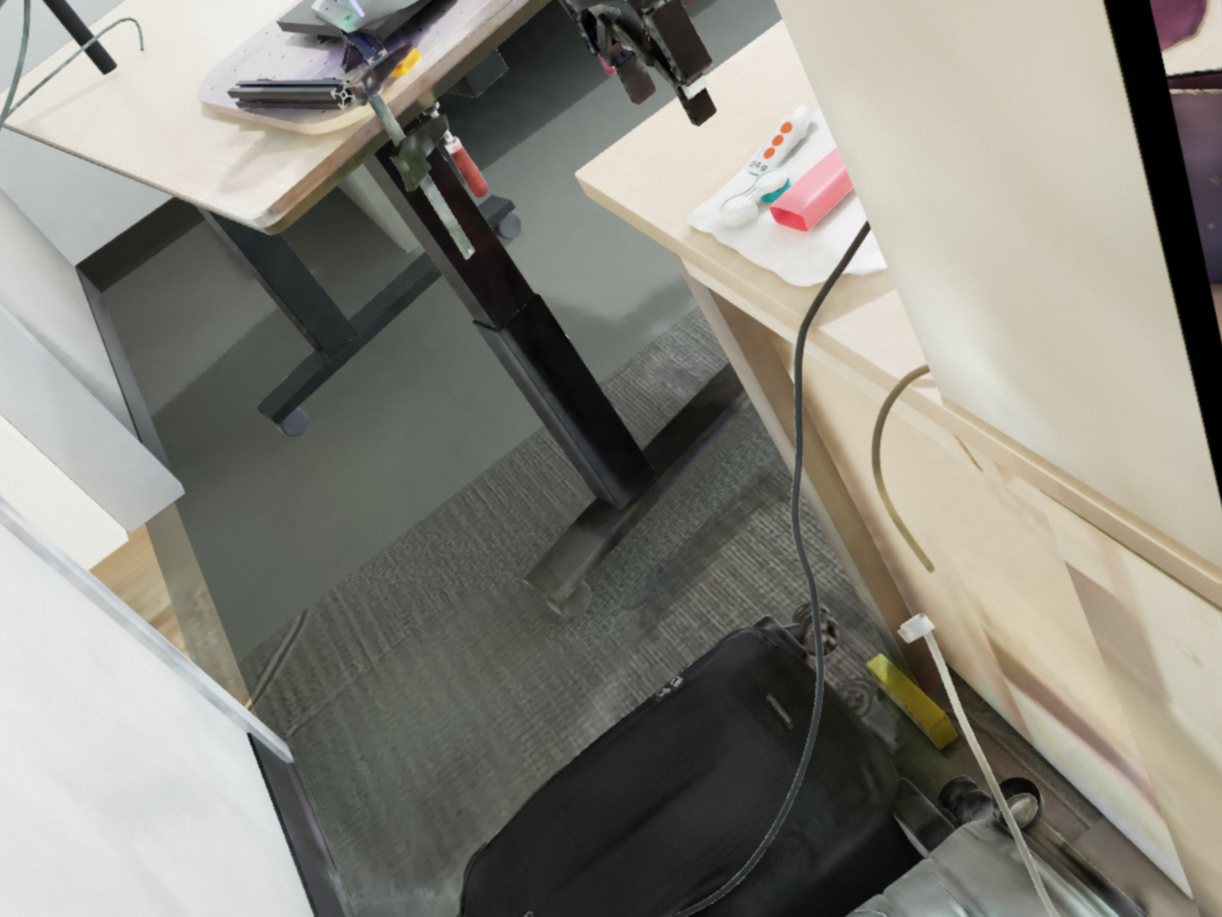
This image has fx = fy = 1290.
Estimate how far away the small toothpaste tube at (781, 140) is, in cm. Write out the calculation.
Actual span ≈ 6.2 cm
Endpoints: (751, 174), (799, 120)
Apparent span = √((799 - 751)² + (174 - 120)²) = 72 px
Distance from the camera = focal length · actual span / apparent span = 1290 · 6.2 / 72 = 111.1 cm
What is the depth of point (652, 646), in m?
1.865
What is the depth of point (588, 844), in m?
1.370
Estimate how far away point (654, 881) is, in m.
1.298
